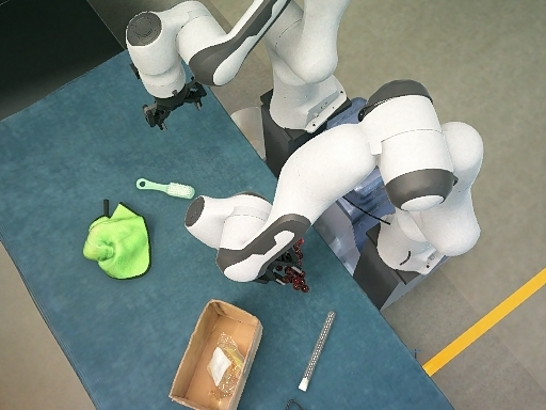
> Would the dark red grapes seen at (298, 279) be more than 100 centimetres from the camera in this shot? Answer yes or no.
Yes.
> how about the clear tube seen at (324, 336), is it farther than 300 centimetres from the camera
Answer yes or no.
No.
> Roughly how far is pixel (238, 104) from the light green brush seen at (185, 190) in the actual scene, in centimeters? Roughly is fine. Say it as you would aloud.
One hundred five centimetres.
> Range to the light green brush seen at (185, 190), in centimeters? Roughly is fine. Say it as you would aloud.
One hundred sixty-six centimetres.
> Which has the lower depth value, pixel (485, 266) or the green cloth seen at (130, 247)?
The green cloth seen at (130, 247).
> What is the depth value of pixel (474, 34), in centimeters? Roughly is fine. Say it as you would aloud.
Two hundred seventy-two centimetres.
